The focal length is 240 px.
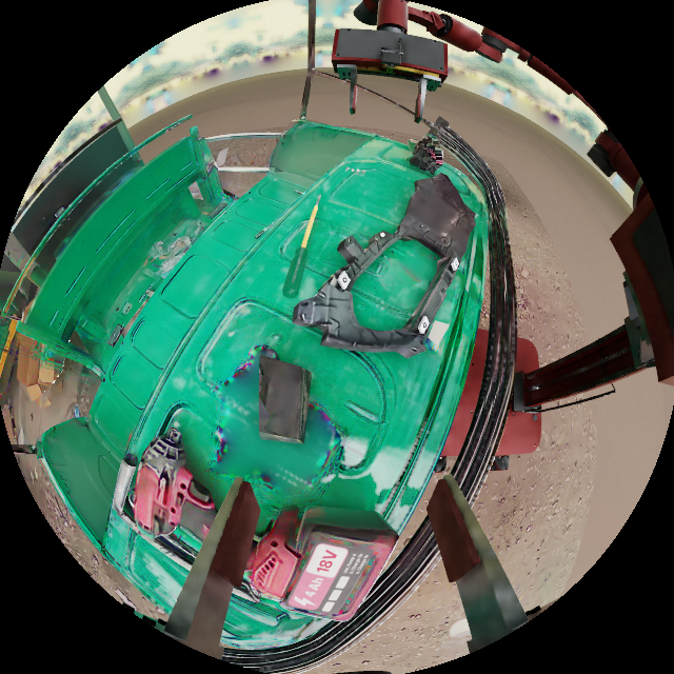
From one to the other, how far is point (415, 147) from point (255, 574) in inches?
33.01

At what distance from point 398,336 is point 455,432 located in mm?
700

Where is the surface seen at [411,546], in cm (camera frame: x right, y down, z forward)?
(9.0, 25.4, 19.8)

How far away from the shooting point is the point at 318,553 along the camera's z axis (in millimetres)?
138

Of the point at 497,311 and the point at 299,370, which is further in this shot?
the point at 497,311

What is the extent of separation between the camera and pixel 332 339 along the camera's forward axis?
9.97 inches

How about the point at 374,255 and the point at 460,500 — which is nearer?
the point at 460,500

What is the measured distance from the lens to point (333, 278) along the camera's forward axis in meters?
0.280

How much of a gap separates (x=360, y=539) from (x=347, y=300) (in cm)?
24.9

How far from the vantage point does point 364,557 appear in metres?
0.132

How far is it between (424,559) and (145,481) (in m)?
0.315

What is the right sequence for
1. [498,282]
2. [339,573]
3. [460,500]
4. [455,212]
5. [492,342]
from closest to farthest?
1. [460,500]
2. [339,573]
3. [492,342]
4. [498,282]
5. [455,212]

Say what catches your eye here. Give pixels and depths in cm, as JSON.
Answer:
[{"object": "dark patterned rag", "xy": [431, 155], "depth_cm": 41.6}, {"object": "dark grey box", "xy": [276, 379], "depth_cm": 22.6}]

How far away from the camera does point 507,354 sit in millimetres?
267

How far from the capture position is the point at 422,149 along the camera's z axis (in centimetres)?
43.6

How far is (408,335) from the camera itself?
0.273 metres

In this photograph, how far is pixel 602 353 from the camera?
1.300ft

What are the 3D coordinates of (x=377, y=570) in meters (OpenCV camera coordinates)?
(0.033, 0.192, 0.125)
